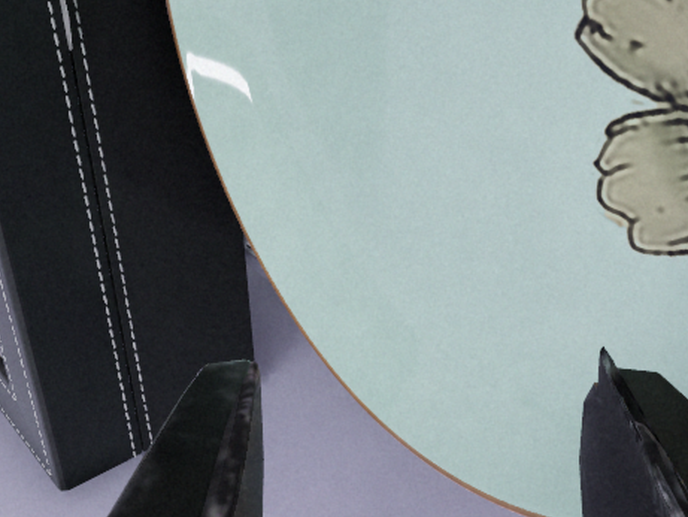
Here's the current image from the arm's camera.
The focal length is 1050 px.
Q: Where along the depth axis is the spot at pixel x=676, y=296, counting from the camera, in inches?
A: Approximately 7.4 inches.
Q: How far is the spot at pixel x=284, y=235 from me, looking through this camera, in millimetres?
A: Approximately 279 millimetres.
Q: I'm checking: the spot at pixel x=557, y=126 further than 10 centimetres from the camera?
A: Yes.
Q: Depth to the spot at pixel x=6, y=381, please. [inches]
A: Approximately 13.7 inches.
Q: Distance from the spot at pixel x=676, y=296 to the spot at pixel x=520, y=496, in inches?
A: Approximately 2.5 inches.
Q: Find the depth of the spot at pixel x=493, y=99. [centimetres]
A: Approximately 20.9 centimetres.
